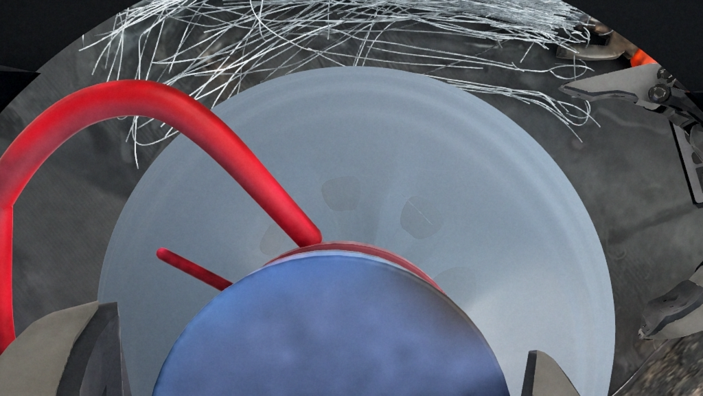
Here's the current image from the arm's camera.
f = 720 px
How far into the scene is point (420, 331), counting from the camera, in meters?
0.124 m

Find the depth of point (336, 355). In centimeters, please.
12.4 cm

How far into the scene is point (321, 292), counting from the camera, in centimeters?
12.4 cm

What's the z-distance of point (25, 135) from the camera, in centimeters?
16.4 cm

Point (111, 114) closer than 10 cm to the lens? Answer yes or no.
No

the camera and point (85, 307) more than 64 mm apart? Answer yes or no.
Yes

